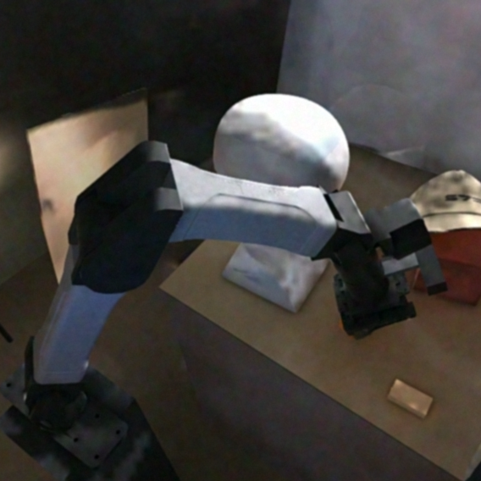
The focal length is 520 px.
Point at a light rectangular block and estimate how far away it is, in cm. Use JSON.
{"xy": [410, 394], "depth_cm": 76.1}
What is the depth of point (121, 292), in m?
0.507
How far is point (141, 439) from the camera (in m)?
0.859
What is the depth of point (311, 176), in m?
0.663
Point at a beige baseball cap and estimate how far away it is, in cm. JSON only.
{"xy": [471, 208], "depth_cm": 84.2}
